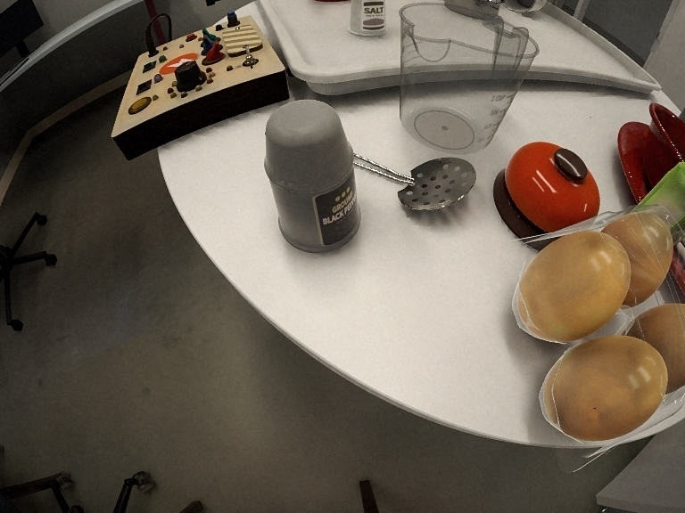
The breadth of the grey pepper shaker seen at (313, 218) is about 4 centimetres.
Measured in 3D, the distance from the grey pepper shaker seen at (313, 218) to the clear measuring cup seen at (449, 80) is 10 centimetres.
Of the clear measuring cup seen at (449, 80) and the wooden busy board seen at (177, 85), the more remote from the camera is the wooden busy board.
